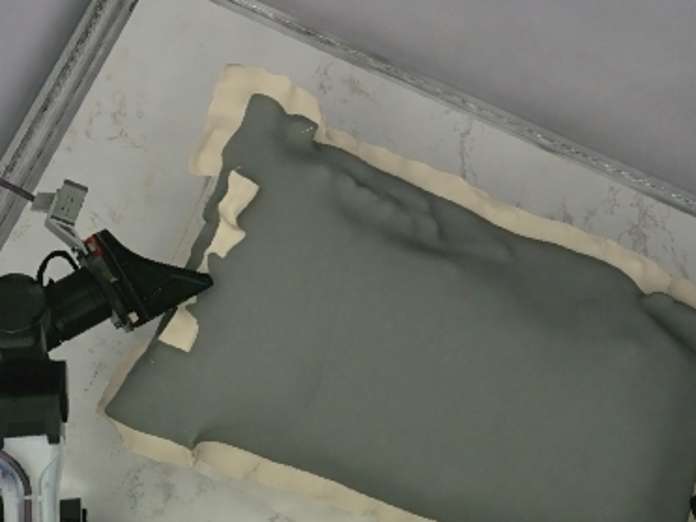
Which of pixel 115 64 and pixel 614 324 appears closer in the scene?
pixel 614 324

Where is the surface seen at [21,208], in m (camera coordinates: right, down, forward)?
(-0.428, -0.069, 1.822)

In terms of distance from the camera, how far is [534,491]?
142.9 centimetres

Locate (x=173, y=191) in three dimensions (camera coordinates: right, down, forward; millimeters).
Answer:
(-229, -91, 1820)

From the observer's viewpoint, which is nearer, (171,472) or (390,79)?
(171,472)

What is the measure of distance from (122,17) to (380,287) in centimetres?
70.5

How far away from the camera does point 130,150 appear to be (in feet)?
6.001

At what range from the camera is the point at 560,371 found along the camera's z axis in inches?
56.52

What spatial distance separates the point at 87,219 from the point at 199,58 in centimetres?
27.2

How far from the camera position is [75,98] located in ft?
6.187

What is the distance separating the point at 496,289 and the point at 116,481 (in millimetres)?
557

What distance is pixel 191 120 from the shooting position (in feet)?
6.074

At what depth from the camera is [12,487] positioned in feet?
4.182

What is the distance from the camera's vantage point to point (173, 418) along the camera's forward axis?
1.400 metres

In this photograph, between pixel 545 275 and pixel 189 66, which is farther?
pixel 189 66

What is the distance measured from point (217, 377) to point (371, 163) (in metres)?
0.315

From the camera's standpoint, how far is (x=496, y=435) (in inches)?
55.77
